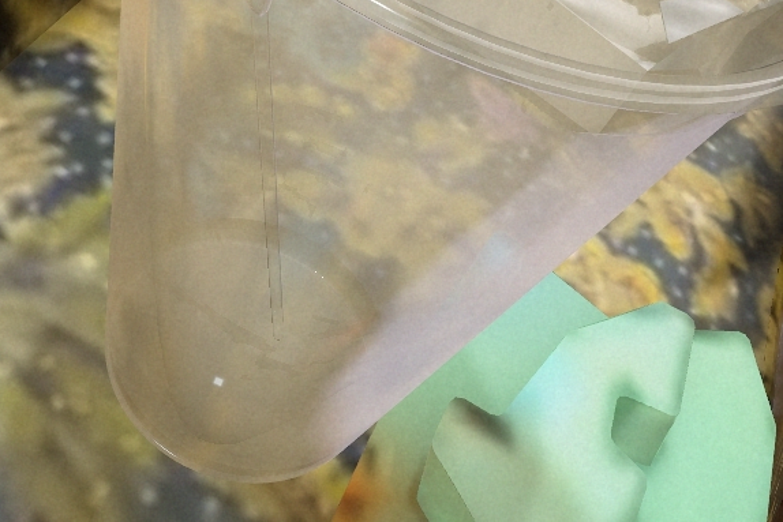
Euclidean distance to the spot at pixel x=399, y=454 from fingertips: 8 cm
sideways move to the spot at pixel x=527, y=489: 3 cm right
left/right shift for the spot at pixel x=553, y=432: 3 cm right
forward distance from fingertips along the gripper's pointing direction to the spot at pixel x=553, y=432: 6 cm
sensor-to-spot at pixel x=527, y=489 distance: 17 cm
